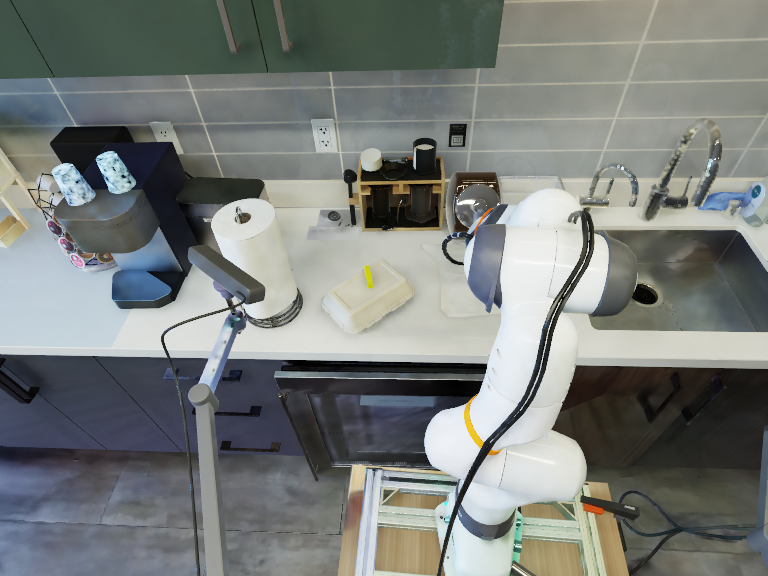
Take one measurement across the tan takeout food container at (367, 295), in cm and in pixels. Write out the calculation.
True size ≈ 22.0 cm
Endpoints: (333, 319), (400, 274)
Size in pixels = sqrt((400 - 333)^2 + (319 - 274)^2) = 81 px
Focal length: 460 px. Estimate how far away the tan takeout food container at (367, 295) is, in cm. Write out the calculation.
Depth = focal length * true size / size in pixels = 460 * 22.0 / 81 = 124.9 cm
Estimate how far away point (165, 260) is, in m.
1.34
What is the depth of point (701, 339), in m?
1.18
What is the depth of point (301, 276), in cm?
138.3
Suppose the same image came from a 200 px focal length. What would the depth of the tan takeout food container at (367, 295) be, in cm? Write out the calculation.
Depth = focal length * true size / size in pixels = 200 * 22.0 / 81 = 54.3 cm
